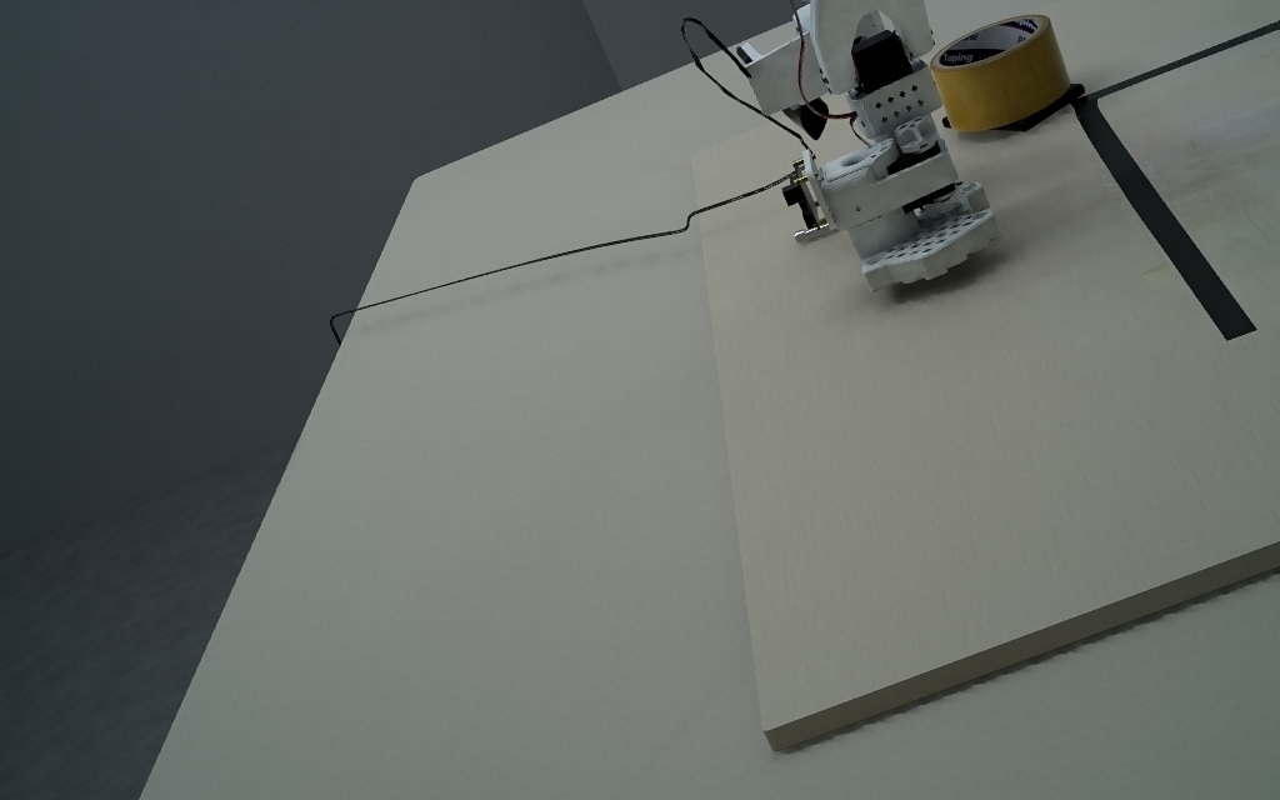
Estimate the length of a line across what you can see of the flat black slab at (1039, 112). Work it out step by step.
Actual size ≈ 6.5 cm
Opposite edges: (1006, 131), (1084, 87)
Apparent size = √((1084 − 1006)² + (131 − 87)²) = 90 px
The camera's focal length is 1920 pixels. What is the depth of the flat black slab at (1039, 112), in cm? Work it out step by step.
Depth = focal length × actual size ÷ apparent size = 1920 × 6.5 ÷ 90 = 138.7 cm
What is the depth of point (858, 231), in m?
1.190
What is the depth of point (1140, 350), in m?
0.996
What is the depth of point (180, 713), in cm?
112.3
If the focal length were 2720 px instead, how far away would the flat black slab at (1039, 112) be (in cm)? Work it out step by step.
Depth = focal length × actual size ÷ apparent size = 2720 × 6.5 ÷ 90 = 196.4 cm
